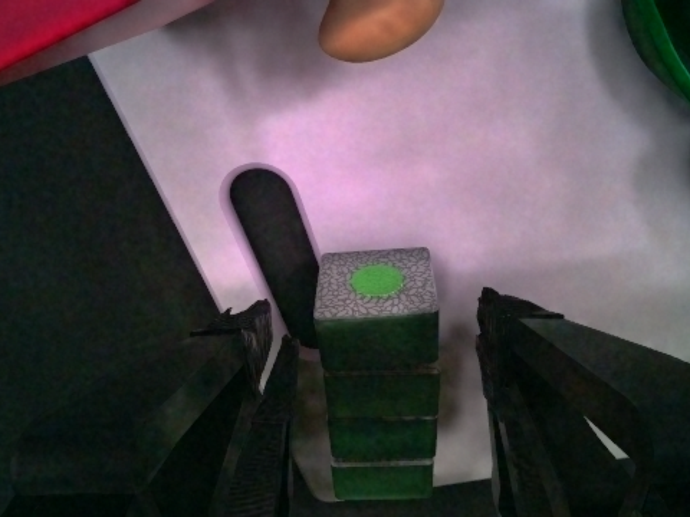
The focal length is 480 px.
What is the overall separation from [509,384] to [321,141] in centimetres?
8.9

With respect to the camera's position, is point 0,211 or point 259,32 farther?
point 0,211

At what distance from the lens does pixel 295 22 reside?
0.429 ft

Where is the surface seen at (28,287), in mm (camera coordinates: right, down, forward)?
(-123, 11, 188)

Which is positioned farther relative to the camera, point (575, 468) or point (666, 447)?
point (575, 468)

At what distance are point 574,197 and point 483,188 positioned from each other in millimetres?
30

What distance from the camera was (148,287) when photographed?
0.187 meters

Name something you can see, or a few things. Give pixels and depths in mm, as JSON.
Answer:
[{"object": "green block", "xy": [388, 440], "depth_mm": 165}]

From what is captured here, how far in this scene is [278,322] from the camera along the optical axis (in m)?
0.187

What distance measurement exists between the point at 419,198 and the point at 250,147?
0.184 feet

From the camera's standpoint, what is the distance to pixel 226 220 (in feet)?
0.535

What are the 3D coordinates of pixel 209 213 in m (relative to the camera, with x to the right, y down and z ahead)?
(-0.045, -0.015, 0.162)

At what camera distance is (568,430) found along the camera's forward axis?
0.371ft

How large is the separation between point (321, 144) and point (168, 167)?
0.162ft

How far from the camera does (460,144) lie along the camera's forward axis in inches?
5.80

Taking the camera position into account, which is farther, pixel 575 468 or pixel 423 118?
pixel 423 118

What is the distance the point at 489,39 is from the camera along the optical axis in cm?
13.2

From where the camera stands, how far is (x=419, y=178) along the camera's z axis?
154 mm
